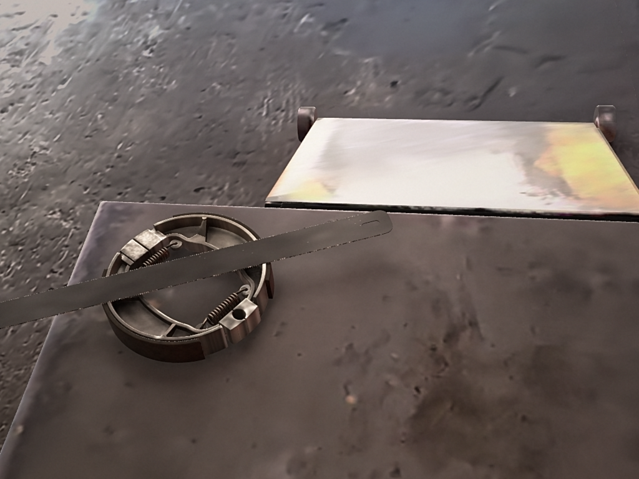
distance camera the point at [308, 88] 1076 millimetres
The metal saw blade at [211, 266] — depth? 617 millimetres
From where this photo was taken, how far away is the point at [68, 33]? 1184 millimetres
